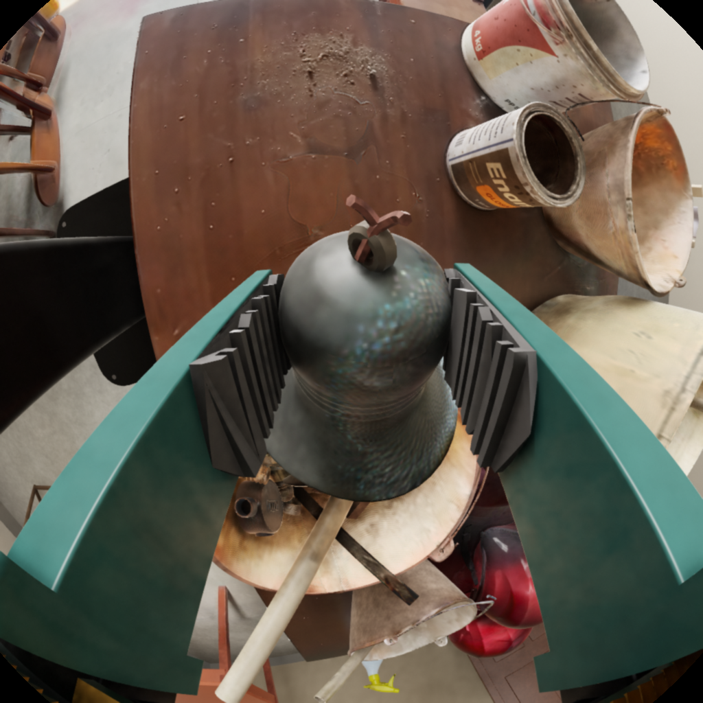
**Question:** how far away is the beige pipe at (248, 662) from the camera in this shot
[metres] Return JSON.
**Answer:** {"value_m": 0.183}

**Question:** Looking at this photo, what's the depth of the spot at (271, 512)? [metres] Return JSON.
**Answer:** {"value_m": 0.286}

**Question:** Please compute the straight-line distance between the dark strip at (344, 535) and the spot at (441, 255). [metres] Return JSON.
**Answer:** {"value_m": 0.341}

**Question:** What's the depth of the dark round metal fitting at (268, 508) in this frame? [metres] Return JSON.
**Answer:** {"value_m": 0.283}

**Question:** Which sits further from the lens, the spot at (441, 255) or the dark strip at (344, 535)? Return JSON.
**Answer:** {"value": "spot at (441, 255)"}

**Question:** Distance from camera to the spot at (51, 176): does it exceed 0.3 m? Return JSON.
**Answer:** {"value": true}

